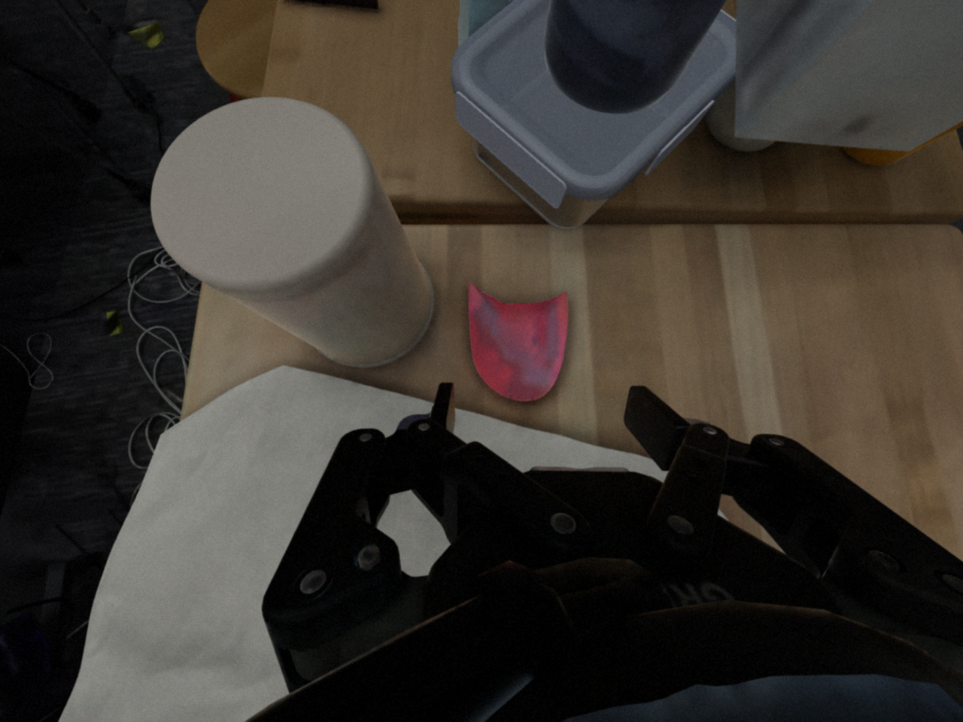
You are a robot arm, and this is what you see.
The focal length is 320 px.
Query: Figure out the three-component gripper-frame offset to the pink curved sheet located at (505, 340). Report lengths in cm.
Result: 1.1 centimetres to the left, then 0.7 centimetres up, then 6.6 centimetres forward.
Query: The distance from the gripper fingertips to point (677, 156) is what?
Options: 7.4 centimetres | 13.5 centimetres | 44.7 centimetres | 24.5 centimetres
Result: 24.5 centimetres
Query: To grab point (874, 370), do I steer left or right?
Options: left | right
Result: right
Query: how far in front of the tool tip is point (874, 370), along the approach
Options: 9.5 centimetres | 5.8 centimetres | 3.6 centimetres | 2.2 centimetres
Result: 5.8 centimetres
